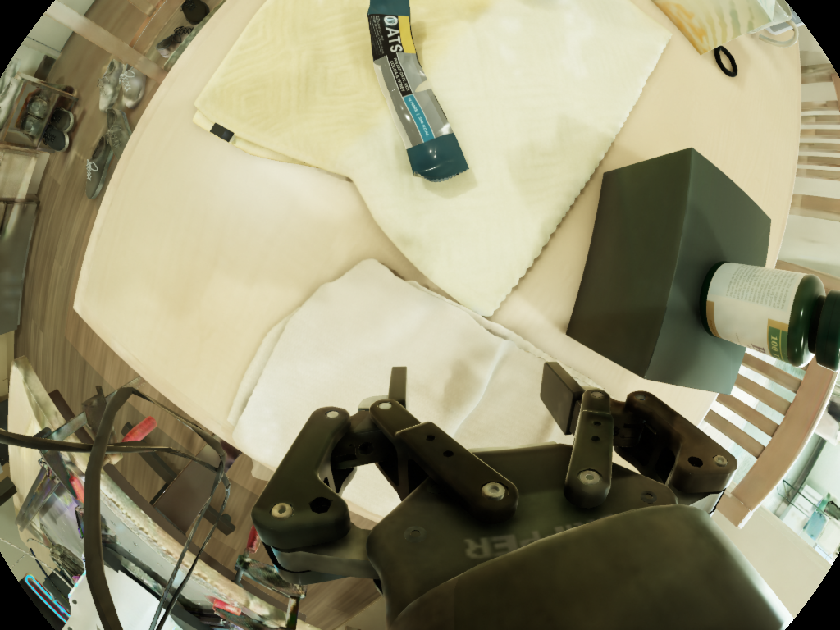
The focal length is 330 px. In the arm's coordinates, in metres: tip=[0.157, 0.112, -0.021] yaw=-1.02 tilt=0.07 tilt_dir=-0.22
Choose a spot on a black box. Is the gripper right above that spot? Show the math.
Black box: at (640, 261)
Where the gripper would land: (450, 336)
Error right in the image ≈ 0.122 m
Error up in the image ≈ 0.063 m
Image right, in the arm's axes = (cos(yaw), sin(yaw)) = (cos(-1.02), sin(-1.02)) = (0.523, -0.852)
Image up, in the arm's axes = (-sin(yaw), cos(yaw)) = (0.852, 0.523)
Move = error right × image right + error up × image up = 0.122 × (0.523, -0.852) + 0.063 × (0.852, 0.523) = (0.117, -0.071) m
New position = tip + move = (0.157, 0.112) + (0.117, -0.071) = (0.274, 0.041) m
Length of the move = √(0.117² + (-0.071)²) = 0.137 m
Lined up (within 0.02 m)? 0.137 ≥ 0.02, so no
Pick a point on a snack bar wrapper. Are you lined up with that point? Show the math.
Snack bar wrapper: at (390, 57)
Where the gripper would land: (450, 336)
Error right in the image ≈ -0.043 m
Error up in the image ≈ 0.206 m
Image right, in the arm's axes = (cos(yaw), sin(yaw)) = (cos(-1.02), sin(-1.02)) = (0.523, -0.852)
Image up, in the arm's axes = (-sin(yaw), cos(yaw)) = (0.852, 0.523)
Move = error right × image right + error up × image up = -0.043 × (0.523, -0.852) + 0.206 × (0.852, 0.523) = (0.153, 0.144) m
New position = tip + move = (0.157, 0.112) + (0.153, 0.144) = (0.310, 0.256) m
Length of the move = √(0.153² + 0.144²) = 0.210 m
Lined up (within 0.02 m)? 0.210 ≥ 0.02, so no
